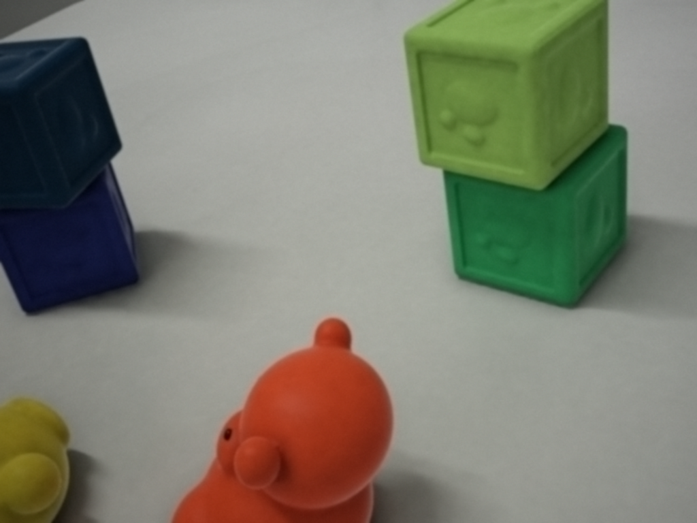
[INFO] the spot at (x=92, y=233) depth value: 38.9 centimeters
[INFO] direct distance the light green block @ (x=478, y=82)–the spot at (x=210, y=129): 27.8 centimeters
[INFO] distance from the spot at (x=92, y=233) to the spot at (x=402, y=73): 26.0 centimeters
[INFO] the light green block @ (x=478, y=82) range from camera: 30.4 centimeters
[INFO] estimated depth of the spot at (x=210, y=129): 54.8 centimeters
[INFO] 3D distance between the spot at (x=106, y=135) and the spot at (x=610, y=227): 22.0 centimeters
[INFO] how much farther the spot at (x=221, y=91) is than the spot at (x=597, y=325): 26.8 centimeters
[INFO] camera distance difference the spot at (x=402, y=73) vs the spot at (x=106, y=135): 18.4 centimeters
